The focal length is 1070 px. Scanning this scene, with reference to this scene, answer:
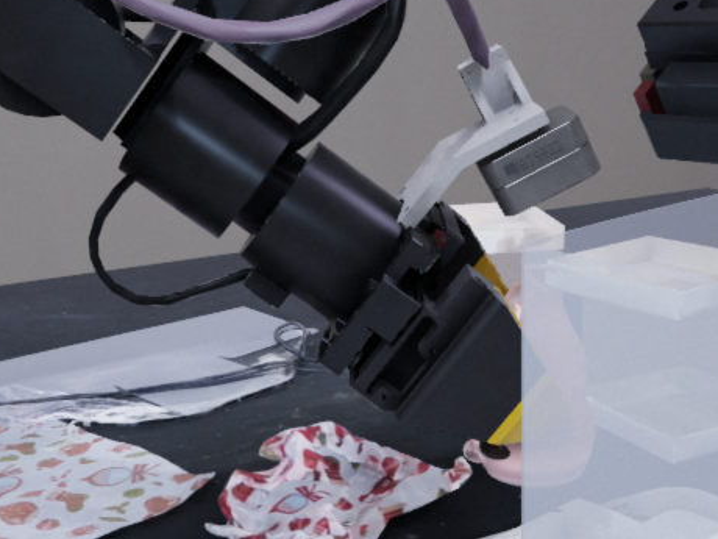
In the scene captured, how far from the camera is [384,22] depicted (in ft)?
1.327

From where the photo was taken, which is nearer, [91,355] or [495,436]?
[495,436]

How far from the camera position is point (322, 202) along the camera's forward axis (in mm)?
412

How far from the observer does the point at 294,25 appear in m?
0.349

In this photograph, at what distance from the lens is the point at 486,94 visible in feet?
1.434

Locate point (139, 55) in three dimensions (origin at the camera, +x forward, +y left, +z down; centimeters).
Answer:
(38.1, 7.7, -7.5)

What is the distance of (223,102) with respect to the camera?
40.8cm

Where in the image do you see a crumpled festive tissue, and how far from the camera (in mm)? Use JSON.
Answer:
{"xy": [339, 505], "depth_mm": 610}

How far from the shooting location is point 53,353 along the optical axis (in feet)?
2.966

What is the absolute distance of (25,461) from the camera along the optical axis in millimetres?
694

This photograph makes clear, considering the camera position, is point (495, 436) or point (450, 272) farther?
point (450, 272)

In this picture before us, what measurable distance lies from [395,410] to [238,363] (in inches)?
18.57

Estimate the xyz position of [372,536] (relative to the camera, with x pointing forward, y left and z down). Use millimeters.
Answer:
(560, -7, 141)

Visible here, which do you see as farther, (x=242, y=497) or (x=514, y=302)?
(x=242, y=497)

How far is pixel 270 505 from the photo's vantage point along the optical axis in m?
0.600

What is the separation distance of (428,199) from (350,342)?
62 millimetres

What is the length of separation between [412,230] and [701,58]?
0.246m

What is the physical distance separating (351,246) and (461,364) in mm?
63
